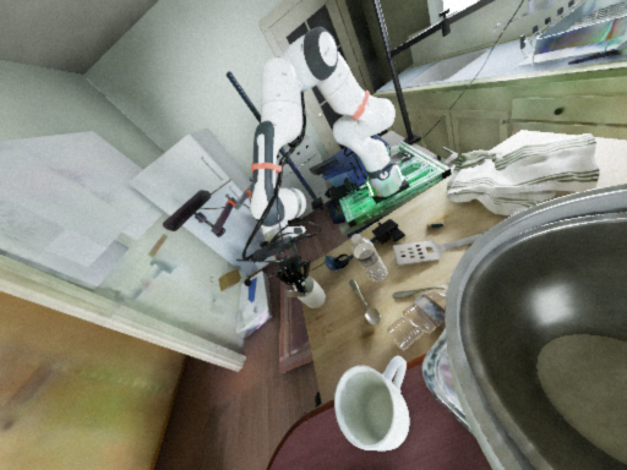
> Of the two, the white cup seen at x=369, y=425 and the clear plastic bottle seen at x=419, y=313, which is closest to the camera?
white cup
> i need the depth for the slotted metal spatula seen at x=436, y=247
Measure in centimeters. Leave out the unit.
62
> Next: depth of the kitchen drawer seen at x=596, y=107 minus depth of the silver metal bowl seen at x=603, y=205. Measure in centimeters. Leave out the unit.
67
> Find the distance between the silver metal bowl seen at x=603, y=205 and the kitchen drawer seen at x=596, y=107. Measure in centimeters. Leave out the unit.
128
> Estimate how far from the lens the spot at pixel x=213, y=334 is. Measure in centimeters. Leave out the unit.
178
> Based on this photo, what's the distance between the striped cloth towel seen at x=548, y=160 and the white cup seen at x=369, y=425 in centimeters? Leave out the unit.
79
